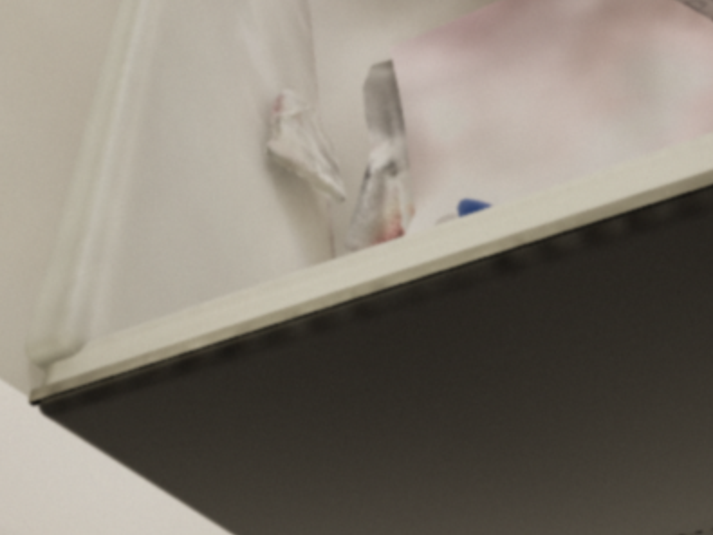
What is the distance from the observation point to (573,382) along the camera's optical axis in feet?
0.433

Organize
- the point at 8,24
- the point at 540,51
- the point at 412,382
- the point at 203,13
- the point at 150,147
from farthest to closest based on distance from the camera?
the point at 540,51 → the point at 203,13 → the point at 150,147 → the point at 8,24 → the point at 412,382

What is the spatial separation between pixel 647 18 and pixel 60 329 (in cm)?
25.2

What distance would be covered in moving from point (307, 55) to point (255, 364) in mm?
340

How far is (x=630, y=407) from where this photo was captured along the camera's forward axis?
142mm

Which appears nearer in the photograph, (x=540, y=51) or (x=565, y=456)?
(x=565, y=456)

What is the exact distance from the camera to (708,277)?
11.1cm

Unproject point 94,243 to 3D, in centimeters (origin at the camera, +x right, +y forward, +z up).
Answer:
(-5.4, 14.0, 0.5)

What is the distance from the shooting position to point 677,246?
10.4 centimetres

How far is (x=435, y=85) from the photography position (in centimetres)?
28.9

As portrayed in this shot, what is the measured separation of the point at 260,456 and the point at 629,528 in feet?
0.381

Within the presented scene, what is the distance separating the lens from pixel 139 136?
0.173 meters

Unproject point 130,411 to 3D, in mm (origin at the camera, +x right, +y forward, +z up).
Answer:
(-41, 125, -26)

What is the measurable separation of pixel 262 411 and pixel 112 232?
0.173 ft

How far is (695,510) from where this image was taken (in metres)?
0.191

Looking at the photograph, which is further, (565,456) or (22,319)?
(565,456)

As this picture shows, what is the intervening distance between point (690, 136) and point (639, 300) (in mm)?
140

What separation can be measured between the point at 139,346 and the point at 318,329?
0.034 metres

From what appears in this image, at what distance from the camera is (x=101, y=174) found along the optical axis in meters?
0.153

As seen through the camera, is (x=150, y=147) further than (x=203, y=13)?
No

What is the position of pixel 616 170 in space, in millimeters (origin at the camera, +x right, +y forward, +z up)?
(40, 106, 15)

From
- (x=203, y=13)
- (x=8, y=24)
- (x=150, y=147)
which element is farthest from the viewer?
(x=203, y=13)

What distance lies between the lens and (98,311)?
0.440 ft
